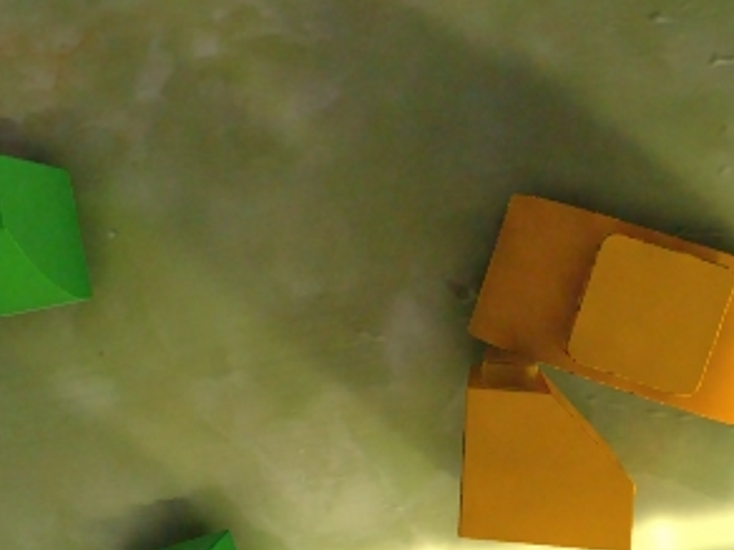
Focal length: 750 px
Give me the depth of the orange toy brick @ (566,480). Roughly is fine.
about 14 cm

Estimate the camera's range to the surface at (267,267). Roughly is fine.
about 18 cm

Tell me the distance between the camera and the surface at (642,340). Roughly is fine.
about 14 cm

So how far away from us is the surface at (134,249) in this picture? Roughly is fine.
about 18 cm

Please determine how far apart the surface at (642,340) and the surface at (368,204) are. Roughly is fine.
about 7 cm

